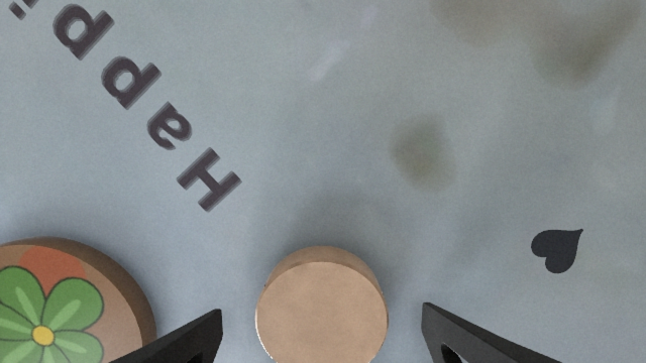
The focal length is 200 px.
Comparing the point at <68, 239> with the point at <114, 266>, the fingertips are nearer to the point at <114, 266>.
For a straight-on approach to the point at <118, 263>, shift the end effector ten centimetres to the left and two centimetres up.
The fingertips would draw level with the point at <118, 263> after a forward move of one centimetre.
